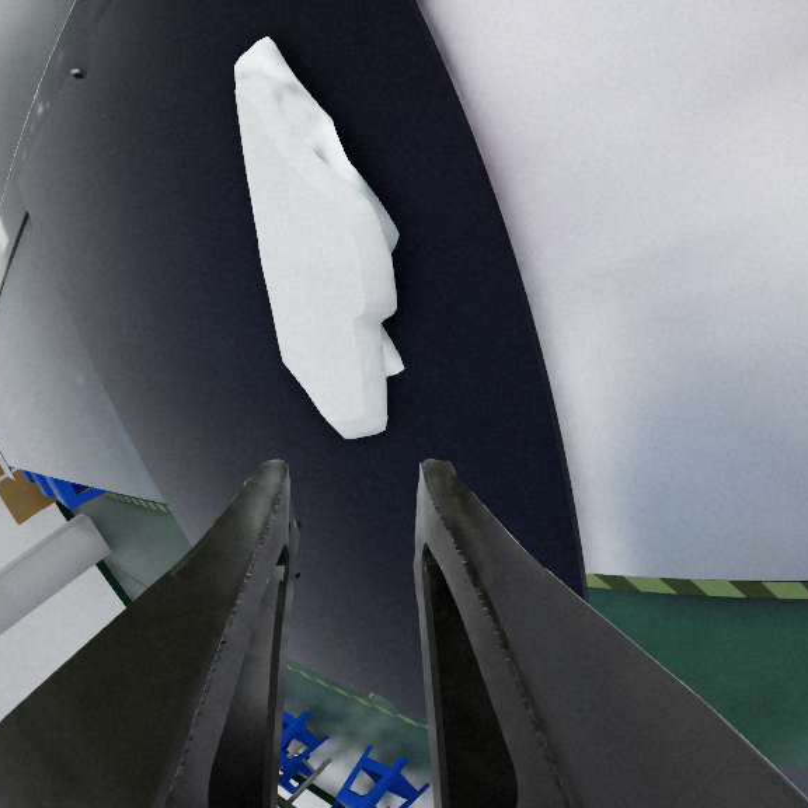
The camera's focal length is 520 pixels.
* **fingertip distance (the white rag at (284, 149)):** 4.6 inches
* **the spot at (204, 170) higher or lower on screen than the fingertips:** higher
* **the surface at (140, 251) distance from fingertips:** 9.3 inches
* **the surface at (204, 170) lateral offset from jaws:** 2.5 inches to the left
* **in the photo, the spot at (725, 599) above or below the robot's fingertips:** below
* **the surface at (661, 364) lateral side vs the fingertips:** right
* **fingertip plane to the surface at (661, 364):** 1.8 inches
